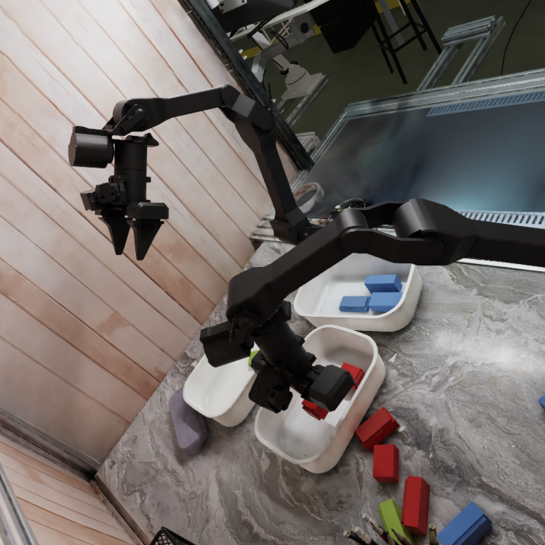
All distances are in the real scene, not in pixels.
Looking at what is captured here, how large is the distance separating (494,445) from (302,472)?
303 mm

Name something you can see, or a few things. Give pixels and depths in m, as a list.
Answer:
- blue rectangular block [474, 519]: 0.641 m
- red rectangular block [421, 501]: 0.692 m

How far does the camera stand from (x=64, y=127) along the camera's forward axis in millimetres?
1069

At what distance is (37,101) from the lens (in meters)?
1.025

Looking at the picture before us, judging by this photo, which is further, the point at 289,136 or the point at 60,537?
the point at 289,136

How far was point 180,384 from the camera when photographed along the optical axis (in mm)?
1170

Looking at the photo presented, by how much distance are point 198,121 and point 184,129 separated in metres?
0.047

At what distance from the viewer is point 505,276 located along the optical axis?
0.876 metres

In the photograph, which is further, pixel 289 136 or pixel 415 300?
pixel 289 136

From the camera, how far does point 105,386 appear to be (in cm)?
119.9

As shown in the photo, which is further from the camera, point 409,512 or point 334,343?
point 334,343

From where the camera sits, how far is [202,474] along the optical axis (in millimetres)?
959

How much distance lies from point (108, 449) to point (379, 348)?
72.9cm

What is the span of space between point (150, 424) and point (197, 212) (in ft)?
1.793

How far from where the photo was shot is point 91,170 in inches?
44.11

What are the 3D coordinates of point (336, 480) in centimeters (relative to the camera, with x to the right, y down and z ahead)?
(10.0, 32.6, 80.4)

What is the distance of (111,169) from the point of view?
3.774 feet

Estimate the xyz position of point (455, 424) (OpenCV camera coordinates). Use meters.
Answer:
(0.269, 0.223, 0.760)
